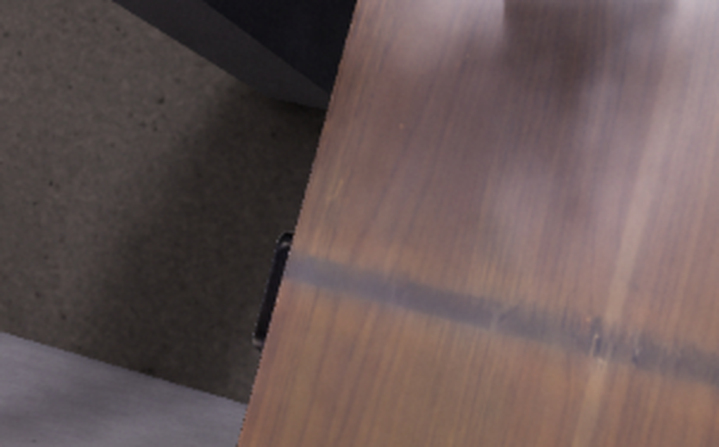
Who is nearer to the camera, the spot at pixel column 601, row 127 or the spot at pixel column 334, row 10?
the spot at pixel column 601, row 127
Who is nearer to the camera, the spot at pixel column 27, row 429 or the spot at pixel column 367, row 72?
the spot at pixel column 367, row 72
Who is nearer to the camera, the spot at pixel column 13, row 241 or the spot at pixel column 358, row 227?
the spot at pixel column 358, row 227
